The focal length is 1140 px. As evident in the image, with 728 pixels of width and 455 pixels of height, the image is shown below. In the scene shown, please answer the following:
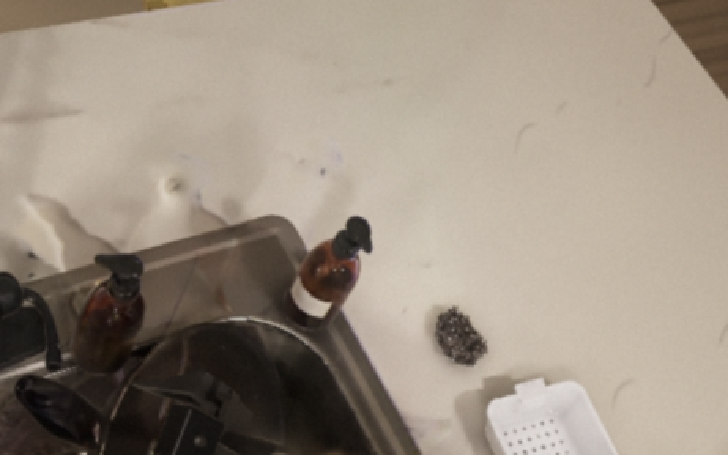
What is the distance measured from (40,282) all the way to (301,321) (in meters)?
0.261

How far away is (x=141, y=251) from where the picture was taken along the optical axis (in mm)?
1157

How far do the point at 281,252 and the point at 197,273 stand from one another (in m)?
0.099

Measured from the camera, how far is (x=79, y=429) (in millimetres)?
957

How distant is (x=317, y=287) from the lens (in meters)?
1.103

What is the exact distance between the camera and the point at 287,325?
1172 millimetres

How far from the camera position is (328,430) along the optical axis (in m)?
1.191

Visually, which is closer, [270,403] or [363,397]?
[363,397]

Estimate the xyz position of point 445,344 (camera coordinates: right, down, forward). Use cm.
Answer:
(8.5, 12.3, 120.8)

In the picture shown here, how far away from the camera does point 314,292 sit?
3.641ft

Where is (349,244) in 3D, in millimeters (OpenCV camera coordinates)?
(-14, 16, 1066)

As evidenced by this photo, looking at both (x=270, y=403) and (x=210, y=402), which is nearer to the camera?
(x=210, y=402)

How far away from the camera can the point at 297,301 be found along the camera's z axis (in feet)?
3.737

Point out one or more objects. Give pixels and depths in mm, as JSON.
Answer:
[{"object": "grey steel wool scrubber", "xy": [467, 350], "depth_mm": 1205}, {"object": "amber pump bottle", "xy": [319, 285], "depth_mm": 1101}, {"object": "reddish-brown pump bottle", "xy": [111, 331], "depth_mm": 990}, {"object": "white perforated basket", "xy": [580, 440], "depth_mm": 1203}, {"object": "black tap lever handle", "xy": [13, 296], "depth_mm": 976}]

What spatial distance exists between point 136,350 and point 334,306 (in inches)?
7.81

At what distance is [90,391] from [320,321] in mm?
238

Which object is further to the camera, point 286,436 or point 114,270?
point 286,436

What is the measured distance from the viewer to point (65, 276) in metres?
1.110
